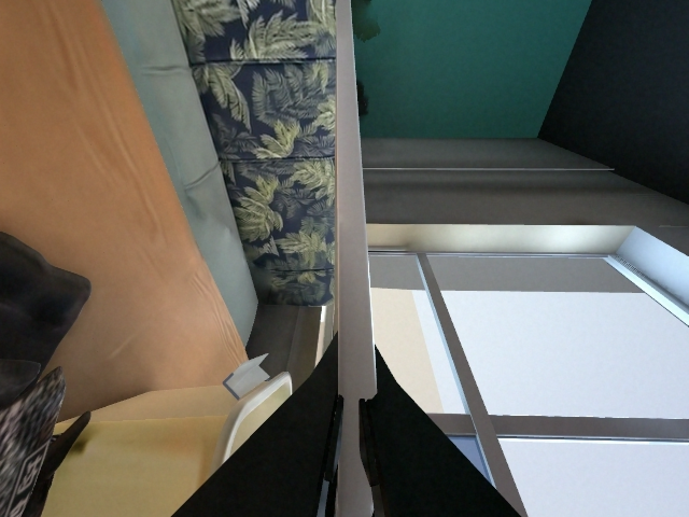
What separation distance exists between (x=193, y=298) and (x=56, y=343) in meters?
0.191

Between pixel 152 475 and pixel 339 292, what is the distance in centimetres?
19.0

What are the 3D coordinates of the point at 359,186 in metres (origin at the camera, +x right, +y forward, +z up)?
(0.005, 0.083, 0.023)

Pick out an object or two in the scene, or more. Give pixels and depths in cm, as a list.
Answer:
- long narrow panel (347, 269): 6.9 cm

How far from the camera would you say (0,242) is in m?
0.154

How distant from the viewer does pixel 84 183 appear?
221mm

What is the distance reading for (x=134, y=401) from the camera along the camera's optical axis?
249 mm

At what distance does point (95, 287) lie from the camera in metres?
0.231

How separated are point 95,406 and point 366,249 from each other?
0.306 m

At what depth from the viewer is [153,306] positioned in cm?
30.0

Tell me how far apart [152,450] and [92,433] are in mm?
54

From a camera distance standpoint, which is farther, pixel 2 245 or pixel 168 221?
pixel 168 221

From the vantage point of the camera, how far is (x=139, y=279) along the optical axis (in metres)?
0.279

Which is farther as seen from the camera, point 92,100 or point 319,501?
point 92,100

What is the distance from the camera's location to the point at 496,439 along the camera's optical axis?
994 mm

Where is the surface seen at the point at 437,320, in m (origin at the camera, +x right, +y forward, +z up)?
(0.523, 1.480, -0.347)

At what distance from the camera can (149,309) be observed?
11.55 inches

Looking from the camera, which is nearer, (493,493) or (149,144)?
(493,493)
